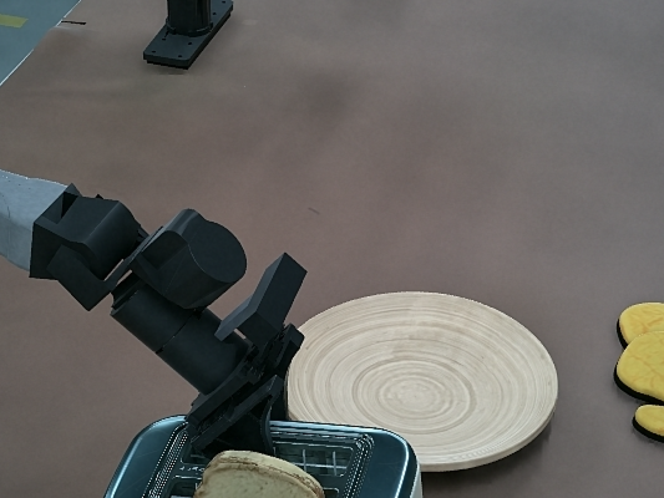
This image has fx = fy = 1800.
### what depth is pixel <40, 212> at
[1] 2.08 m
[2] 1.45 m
2

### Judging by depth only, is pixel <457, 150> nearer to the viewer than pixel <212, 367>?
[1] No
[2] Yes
1

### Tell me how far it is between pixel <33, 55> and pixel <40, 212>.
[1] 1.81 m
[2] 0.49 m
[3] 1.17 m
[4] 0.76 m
3

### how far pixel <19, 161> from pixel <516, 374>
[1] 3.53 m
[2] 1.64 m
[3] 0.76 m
3

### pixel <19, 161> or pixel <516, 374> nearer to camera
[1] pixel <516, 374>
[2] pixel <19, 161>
1

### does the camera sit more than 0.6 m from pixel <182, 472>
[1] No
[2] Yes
2

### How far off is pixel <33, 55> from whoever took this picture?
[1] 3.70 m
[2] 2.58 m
2

